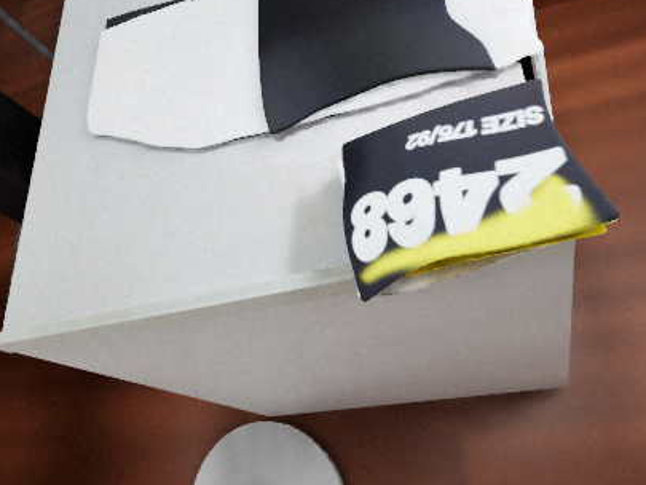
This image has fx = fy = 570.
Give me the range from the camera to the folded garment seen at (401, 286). 43.1 centimeters
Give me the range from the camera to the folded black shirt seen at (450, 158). 43.7 centimeters
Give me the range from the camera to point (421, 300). 55.4 centimeters
